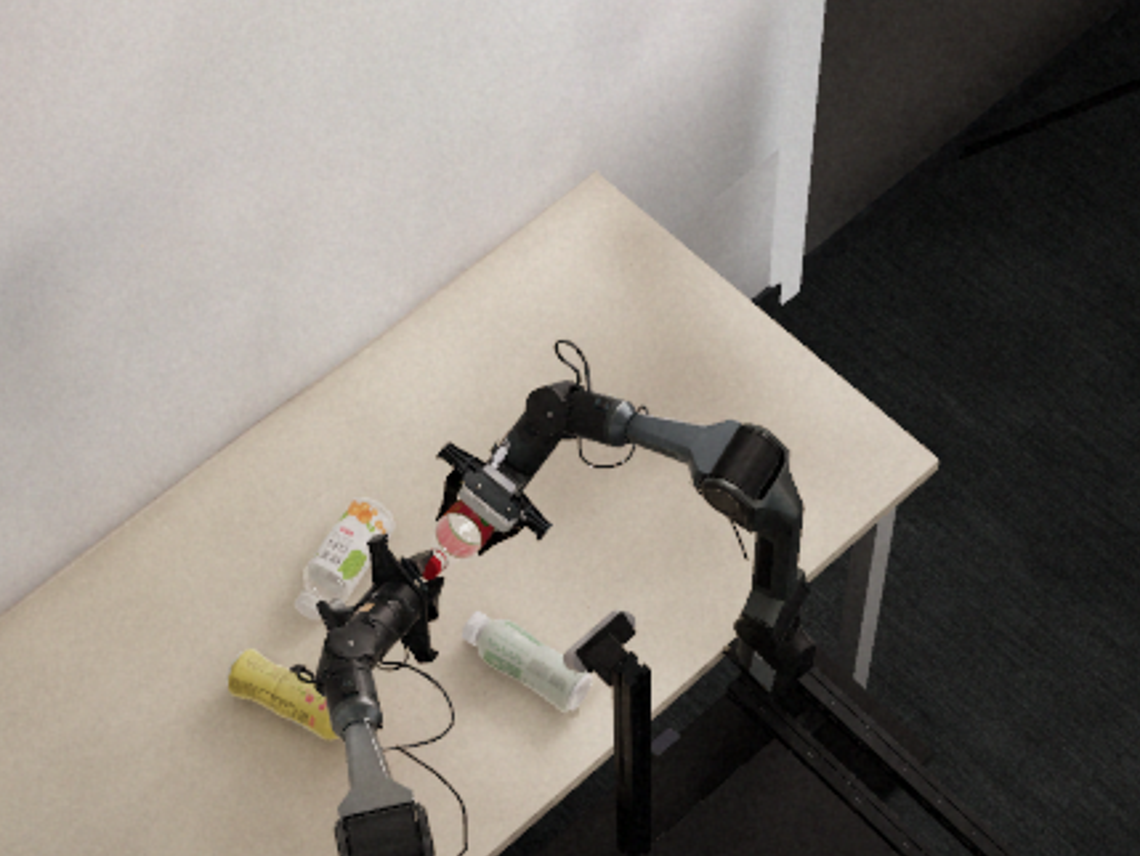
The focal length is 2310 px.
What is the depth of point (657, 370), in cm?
322.3
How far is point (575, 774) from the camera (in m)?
2.886
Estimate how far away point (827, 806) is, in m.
2.857
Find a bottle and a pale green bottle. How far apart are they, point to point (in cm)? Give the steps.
Bottle: at (362, 522), depth ~ 304.0 cm
Pale green bottle: at (508, 644), depth ~ 292.6 cm
Gap across the image ~ 24.1 cm
Depth gap = 304.0 - 292.6 = 11.4 cm
Distance = sqrt(gap across the image**2 + depth gap**2) = sqrt(24.1**2 + 11.4**2) = 26.7 cm
